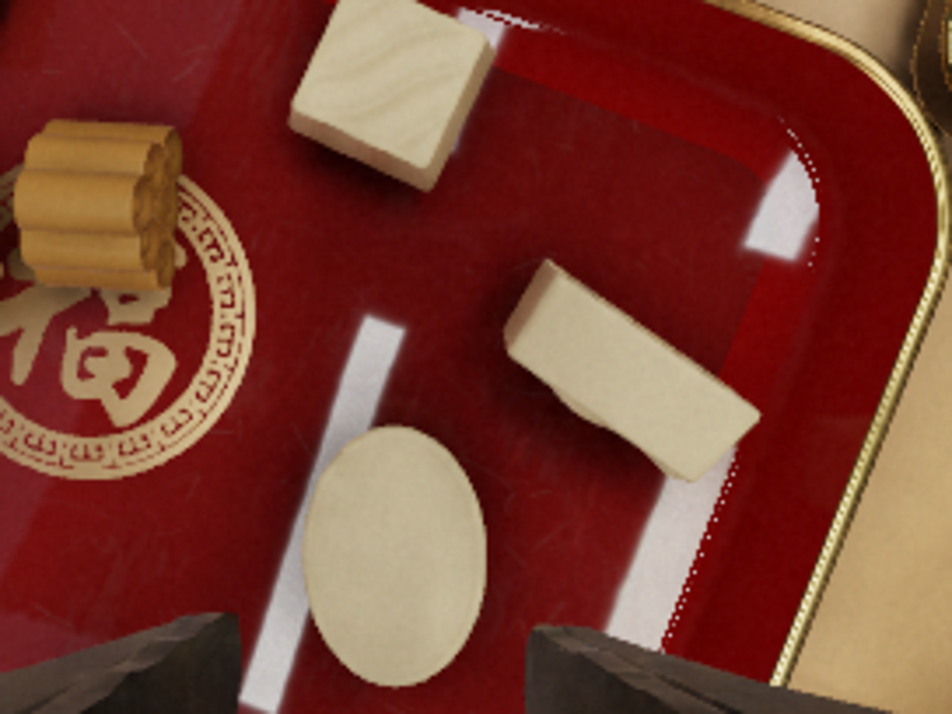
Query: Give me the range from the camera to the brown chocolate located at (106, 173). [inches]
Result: roughly 5.3 in
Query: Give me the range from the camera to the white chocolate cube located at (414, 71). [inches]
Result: roughly 5.3 in
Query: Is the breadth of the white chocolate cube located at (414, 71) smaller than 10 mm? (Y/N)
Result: N
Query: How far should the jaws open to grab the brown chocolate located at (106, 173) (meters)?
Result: roughly 0.026 m
